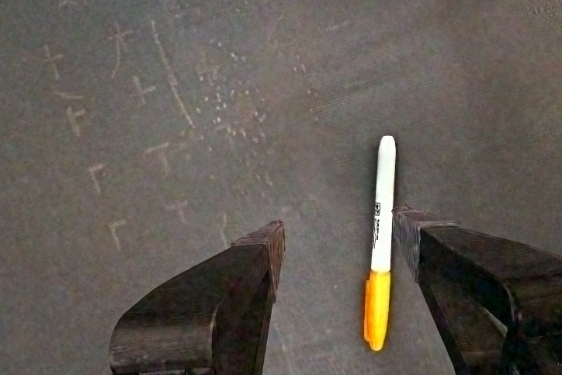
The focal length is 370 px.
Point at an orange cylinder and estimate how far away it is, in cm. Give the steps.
Position in the image: (377, 286)
Opposite edges: (374, 350), (378, 273)
Size in pixels = √((378 - 374)² + (350 - 273)²) = 77 px
True size ≈ 5.1 cm
Depth = focal length · true size / size in pixels = 370 · 5.1 / 77 = 24.5 cm
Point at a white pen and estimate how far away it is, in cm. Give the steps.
Position in the image: (379, 251)
Opposite edges: (380, 273), (387, 135)
Size in pixels = √((387 - 380)² + (273 - 135)²) = 138 px
True size ≈ 8.7 cm
Depth = focal length · true size / size in pixels = 370 · 8.7 / 138 = 23.3 cm
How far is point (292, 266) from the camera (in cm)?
25.1
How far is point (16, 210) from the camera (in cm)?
26.4
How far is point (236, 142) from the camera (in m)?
0.25
